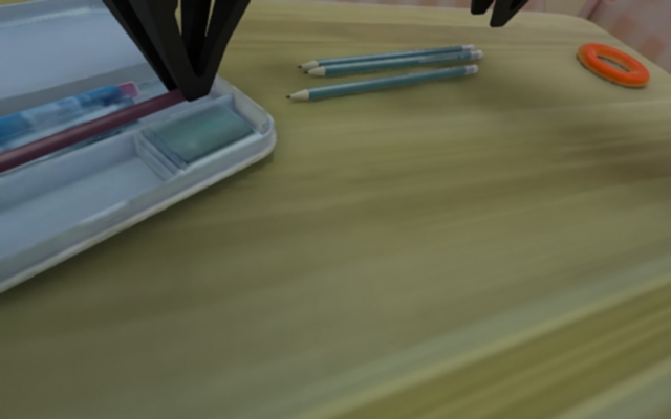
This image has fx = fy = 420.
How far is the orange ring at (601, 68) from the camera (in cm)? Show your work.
True size ~ 7.5 cm
Edge pixels: (579, 47), (648, 81)
Apparent size = sqrt((648 - 579)**2 + (81 - 47)**2) = 77 px
Distance = focal length * true size / apparent size = 420 * 7.5 / 77 = 40.9 cm
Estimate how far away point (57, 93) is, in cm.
21.1
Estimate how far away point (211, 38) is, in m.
0.219
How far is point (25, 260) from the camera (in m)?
0.153
